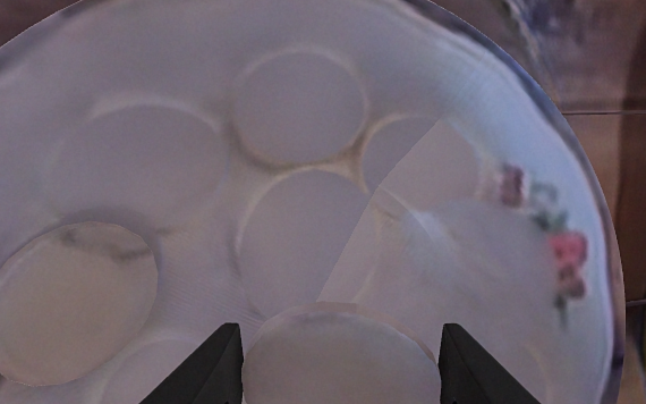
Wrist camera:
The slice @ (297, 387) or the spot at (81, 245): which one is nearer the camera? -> the slice @ (297, 387)
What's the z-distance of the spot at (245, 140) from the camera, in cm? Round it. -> 17 centimeters
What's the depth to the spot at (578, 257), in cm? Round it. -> 18 centimeters
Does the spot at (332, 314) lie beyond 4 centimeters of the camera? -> yes
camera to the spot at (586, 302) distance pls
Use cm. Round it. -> 19 centimeters
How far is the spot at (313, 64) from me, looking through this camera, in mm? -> 162 millimeters
